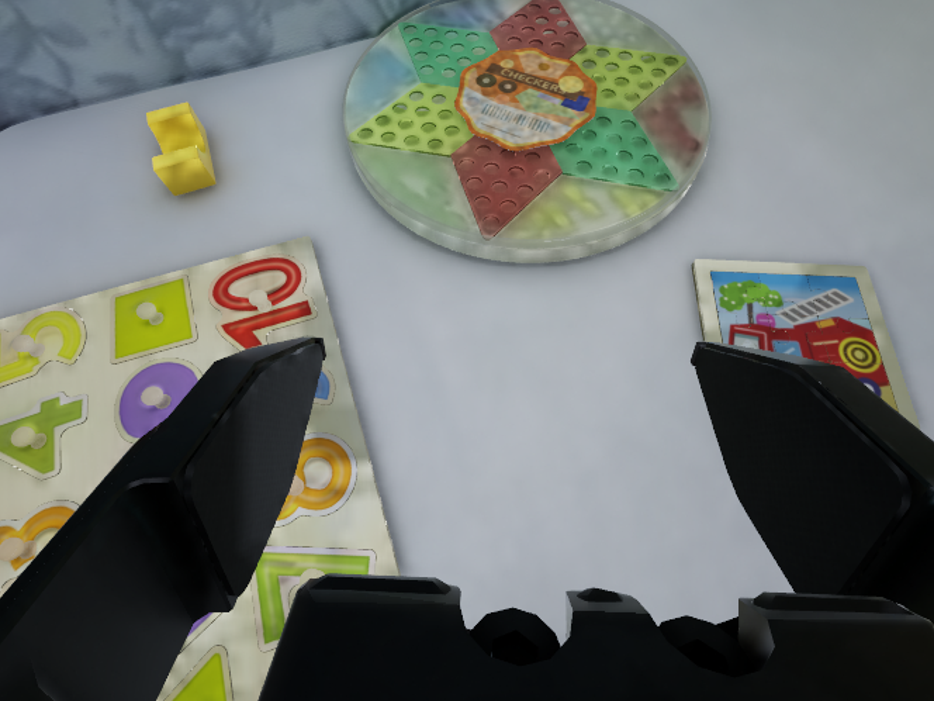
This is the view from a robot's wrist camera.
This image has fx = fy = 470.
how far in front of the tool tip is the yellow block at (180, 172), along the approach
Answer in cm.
24.9 cm.
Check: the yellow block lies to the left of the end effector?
Yes.
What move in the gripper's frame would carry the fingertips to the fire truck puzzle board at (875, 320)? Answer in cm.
23.5 cm to the right / 7.9 cm down / 17.5 cm forward.
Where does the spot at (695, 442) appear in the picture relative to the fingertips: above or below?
Below.
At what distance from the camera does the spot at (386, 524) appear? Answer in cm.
24.8 cm.
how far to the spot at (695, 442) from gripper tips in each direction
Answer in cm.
11.7 cm to the right / 12.8 cm down / 11.4 cm forward.
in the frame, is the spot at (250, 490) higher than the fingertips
No.
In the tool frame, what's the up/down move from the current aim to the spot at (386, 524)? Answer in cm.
15.3 cm down.
